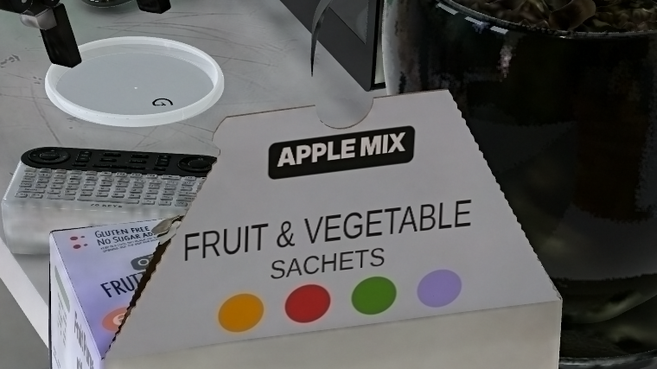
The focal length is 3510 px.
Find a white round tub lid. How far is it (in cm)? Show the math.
Pixel: (162, 95)
Endpoints: (44, 81), (223, 81)
Apparent size = 223 − 44 = 179 px
Actual size ≈ 11.8 cm
Distance = focal length × actual size ÷ apparent size = 3510 × 11.8 ÷ 179 = 231.4 cm
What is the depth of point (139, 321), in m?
1.775
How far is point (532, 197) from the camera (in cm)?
194.1
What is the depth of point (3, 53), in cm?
237.7
